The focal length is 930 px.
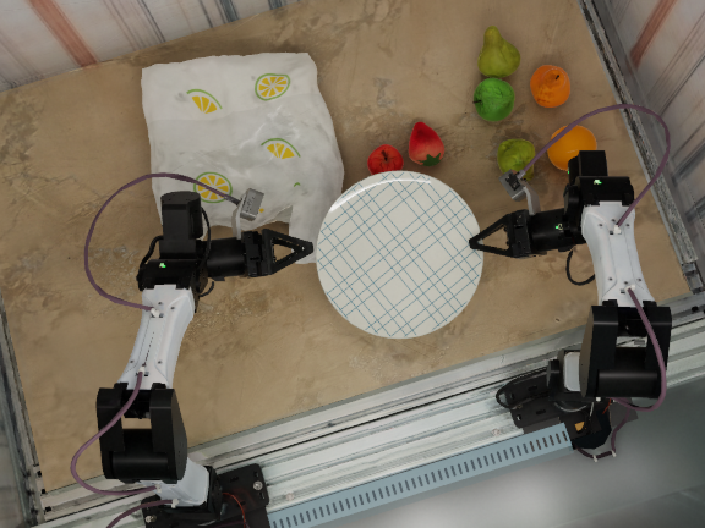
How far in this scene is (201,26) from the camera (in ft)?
5.41

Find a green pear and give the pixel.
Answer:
[503,54]

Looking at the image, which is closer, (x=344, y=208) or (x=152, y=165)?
(x=344, y=208)

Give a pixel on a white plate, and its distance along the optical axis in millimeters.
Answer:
[408, 259], 1404 millimeters

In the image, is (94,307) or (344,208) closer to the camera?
(344,208)

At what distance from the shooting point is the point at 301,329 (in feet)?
5.06

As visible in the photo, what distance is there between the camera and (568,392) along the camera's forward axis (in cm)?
135.4

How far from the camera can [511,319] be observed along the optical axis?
1526 mm

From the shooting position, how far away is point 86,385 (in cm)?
154.1

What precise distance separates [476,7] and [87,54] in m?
0.69

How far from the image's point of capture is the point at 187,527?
147.6 centimetres

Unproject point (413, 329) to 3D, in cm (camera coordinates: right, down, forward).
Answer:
(9.1, 9.8, 139.3)

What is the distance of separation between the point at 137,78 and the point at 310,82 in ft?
1.06

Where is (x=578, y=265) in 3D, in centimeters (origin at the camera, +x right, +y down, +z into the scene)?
(37.4, 0.3, 153.9)

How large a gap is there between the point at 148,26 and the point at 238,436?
28.21 inches

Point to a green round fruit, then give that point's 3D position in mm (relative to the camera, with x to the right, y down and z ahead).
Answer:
[488,105], at (227, -264, 1547)

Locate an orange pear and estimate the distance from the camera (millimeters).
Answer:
[555,87], 1528 millimeters

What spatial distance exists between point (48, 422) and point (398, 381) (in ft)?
1.90

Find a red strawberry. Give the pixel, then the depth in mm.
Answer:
(419, 144), 1545 mm

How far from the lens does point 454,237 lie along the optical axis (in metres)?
1.40

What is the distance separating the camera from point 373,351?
5.012ft
